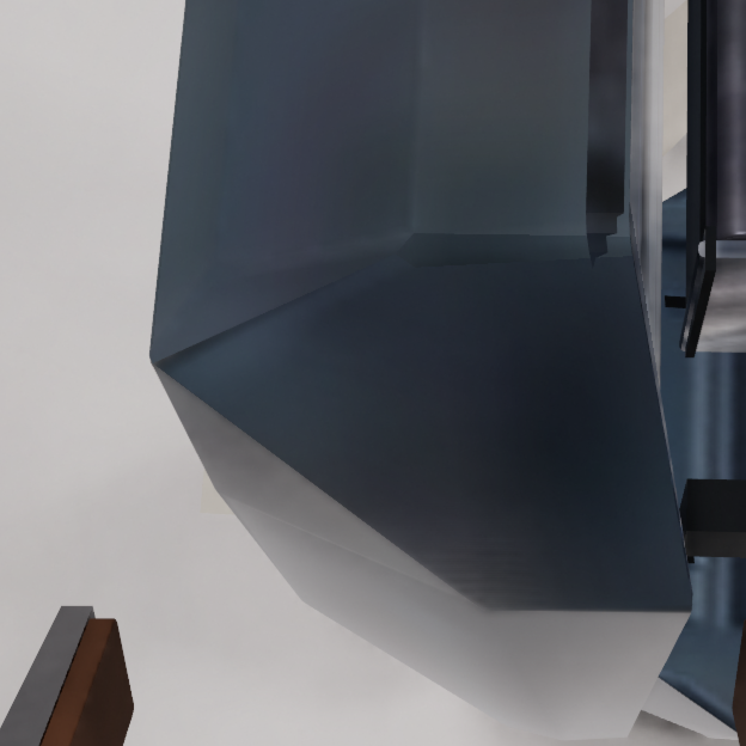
[request] How close are the fingertips to the point at 49,490, distance-wise? (Unit: m)
[reply] Approximately 0.268 m.
